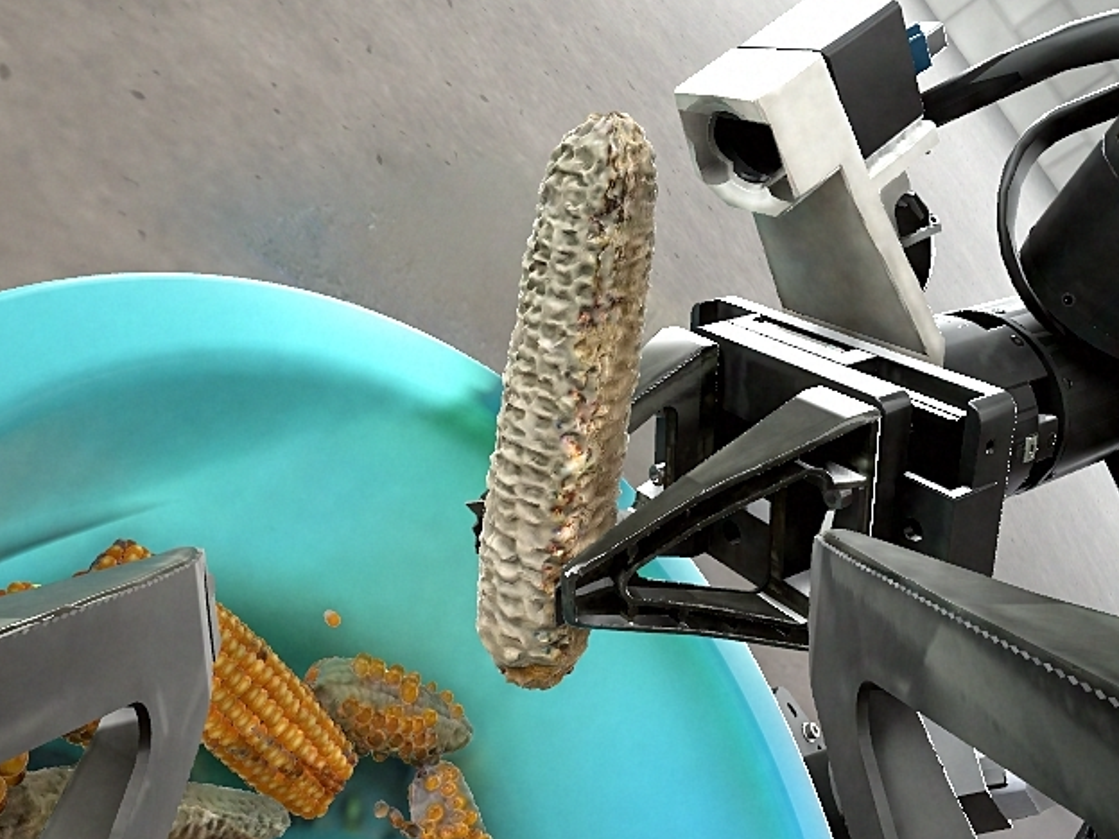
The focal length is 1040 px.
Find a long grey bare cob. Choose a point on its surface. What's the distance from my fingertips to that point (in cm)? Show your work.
Where the fingertips would meet: pixel (513, 591), depth ≈ 11.0 cm
Long grey bare cob: pixel (549, 463), depth ≈ 21.3 cm
Ahead = object depth − fingertip depth = 21.3 − 11.0 = 10.3 cm
Right of the fingertips ≈ 0.2 cm
Down from the fingertips ≈ -0.4 cm
Total distance = √(ahead² + right² + down²) = √(10.3² + 0.2² + (-0.4)²) = 10.3 cm
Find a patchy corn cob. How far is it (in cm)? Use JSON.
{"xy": [440, 726], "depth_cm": 44.2}
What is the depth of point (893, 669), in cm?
8.3
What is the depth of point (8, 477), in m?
0.29
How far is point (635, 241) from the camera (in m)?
0.20
